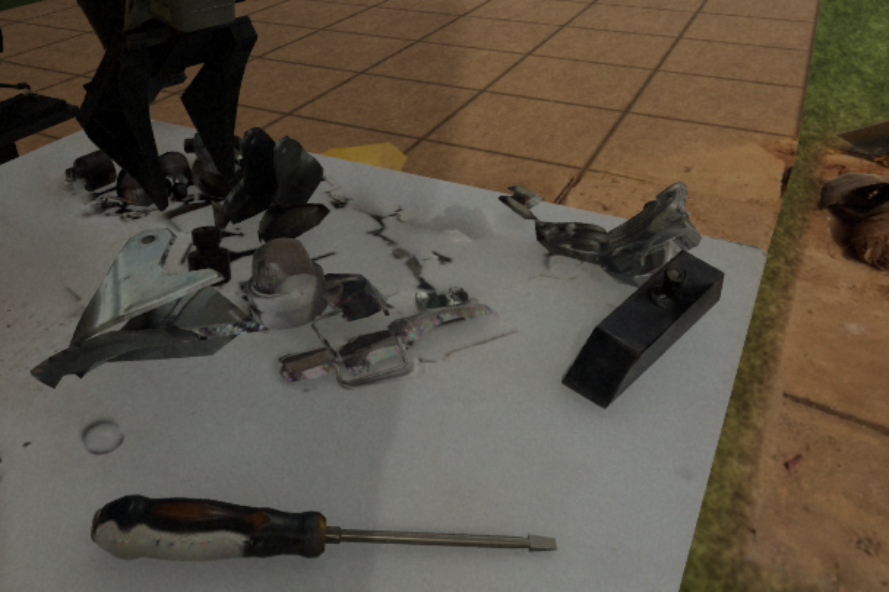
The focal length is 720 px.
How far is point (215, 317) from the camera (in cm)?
47.0
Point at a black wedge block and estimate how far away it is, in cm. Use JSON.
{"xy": [673, 291], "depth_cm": 45.6}
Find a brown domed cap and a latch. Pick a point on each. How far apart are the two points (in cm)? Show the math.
Brown domed cap: pixel (280, 271), depth ≈ 50.6 cm
Latch: pixel (320, 363), depth ≈ 48.3 cm
Offset across the image ≈ 6.9 cm
Depth offset = 50.6 - 48.3 = 2.3 cm
Distance = √(offset across the image² + depth offset²) = √(6.9² + 2.3²) = 7.3 cm
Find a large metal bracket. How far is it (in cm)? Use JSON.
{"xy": [198, 317], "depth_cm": 47.2}
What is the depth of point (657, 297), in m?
0.463
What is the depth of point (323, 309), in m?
0.529
